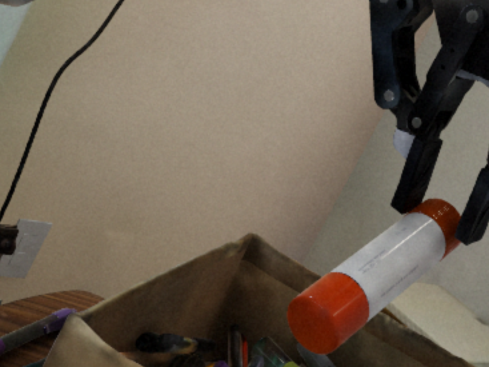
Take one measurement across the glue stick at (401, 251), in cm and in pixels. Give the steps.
True size ≈ 2.6 cm
Edges: (386, 231), (421, 276)
Size in pixels = √((421 - 386)² + (276 - 231)²) = 57 px
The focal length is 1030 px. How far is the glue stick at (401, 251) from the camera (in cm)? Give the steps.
Distance from the camera = focal length · true size / size in pixels = 1030 · 2.6 / 57 = 47.0 cm
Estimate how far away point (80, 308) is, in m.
0.683
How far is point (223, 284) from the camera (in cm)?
62.2
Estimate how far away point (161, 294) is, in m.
0.520
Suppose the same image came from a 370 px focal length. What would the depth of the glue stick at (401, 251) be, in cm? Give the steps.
Distance from the camera = focal length · true size / size in pixels = 370 · 2.6 / 57 = 16.9 cm
